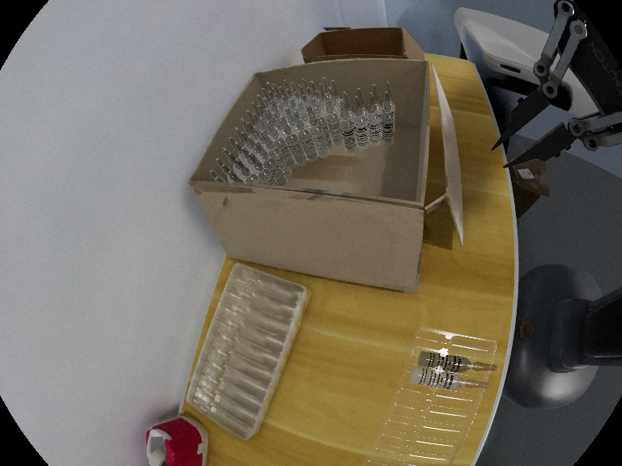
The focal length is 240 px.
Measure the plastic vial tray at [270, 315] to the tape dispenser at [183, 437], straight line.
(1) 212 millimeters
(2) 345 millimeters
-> 1
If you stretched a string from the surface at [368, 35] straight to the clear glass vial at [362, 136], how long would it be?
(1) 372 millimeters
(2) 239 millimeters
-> 2
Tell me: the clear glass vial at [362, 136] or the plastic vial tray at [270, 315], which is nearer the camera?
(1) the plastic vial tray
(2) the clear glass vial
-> 1
